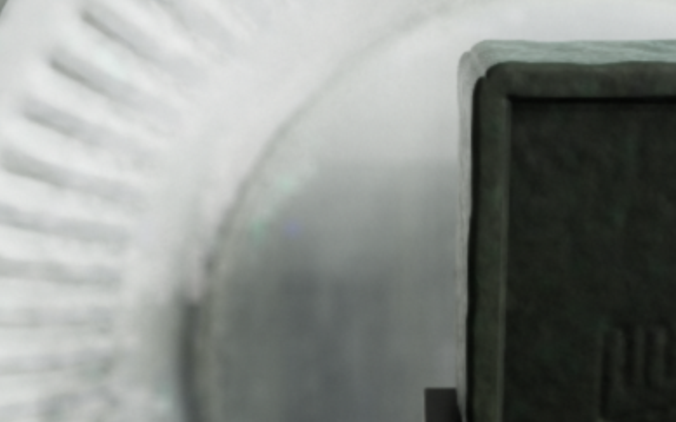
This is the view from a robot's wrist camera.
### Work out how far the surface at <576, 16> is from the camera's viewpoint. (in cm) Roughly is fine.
18 cm

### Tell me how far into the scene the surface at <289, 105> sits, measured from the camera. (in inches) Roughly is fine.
7 in

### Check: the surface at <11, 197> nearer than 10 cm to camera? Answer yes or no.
no

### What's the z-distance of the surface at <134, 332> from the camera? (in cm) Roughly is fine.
19 cm

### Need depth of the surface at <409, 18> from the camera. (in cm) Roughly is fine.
18 cm

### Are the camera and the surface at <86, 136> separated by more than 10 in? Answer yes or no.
no

